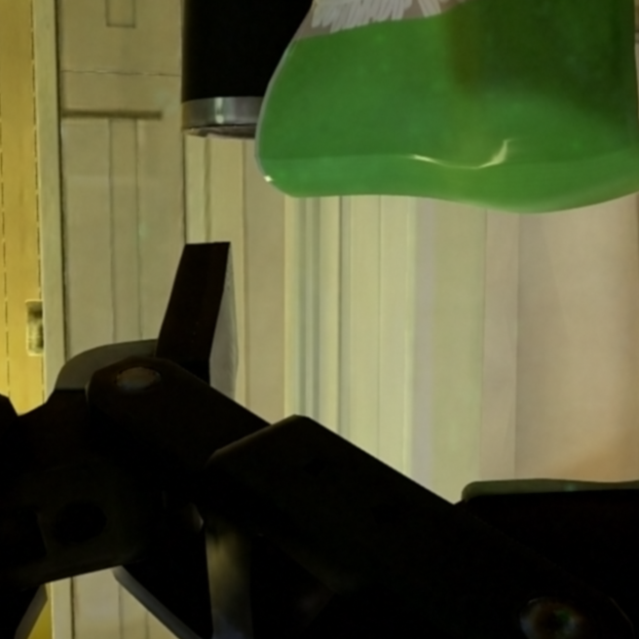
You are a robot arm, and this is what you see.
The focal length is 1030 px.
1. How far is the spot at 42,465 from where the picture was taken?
~111 mm
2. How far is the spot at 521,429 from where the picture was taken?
~1823 mm
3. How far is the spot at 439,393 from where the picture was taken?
~603 mm
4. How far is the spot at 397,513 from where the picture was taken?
~88 mm
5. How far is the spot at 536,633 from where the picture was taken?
~76 mm
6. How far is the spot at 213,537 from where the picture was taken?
~102 mm
